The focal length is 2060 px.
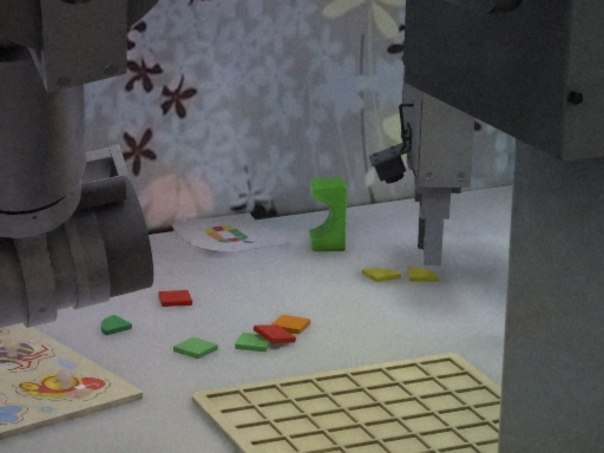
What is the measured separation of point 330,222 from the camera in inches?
73.19

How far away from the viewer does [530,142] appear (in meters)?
1.078

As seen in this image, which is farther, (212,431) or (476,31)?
(212,431)

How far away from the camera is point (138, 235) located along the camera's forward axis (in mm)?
1268

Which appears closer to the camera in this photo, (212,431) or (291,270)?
(212,431)

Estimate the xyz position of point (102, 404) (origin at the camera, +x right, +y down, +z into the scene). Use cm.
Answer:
(-14.7, 13.1, 151.8)

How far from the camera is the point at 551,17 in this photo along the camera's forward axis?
3.428 ft

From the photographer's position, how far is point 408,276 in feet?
5.908

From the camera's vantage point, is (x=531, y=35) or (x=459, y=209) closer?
(x=531, y=35)

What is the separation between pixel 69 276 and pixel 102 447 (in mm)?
237

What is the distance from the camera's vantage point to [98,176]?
1.325 m

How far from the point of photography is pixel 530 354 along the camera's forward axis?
4.035 ft

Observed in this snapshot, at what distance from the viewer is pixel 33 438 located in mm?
1474

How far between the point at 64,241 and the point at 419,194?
23.70 inches

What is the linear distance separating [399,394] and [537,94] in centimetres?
52.4

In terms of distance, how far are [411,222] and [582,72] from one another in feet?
2.976

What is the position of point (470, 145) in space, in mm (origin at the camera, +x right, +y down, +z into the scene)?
(138, -66, 1692)
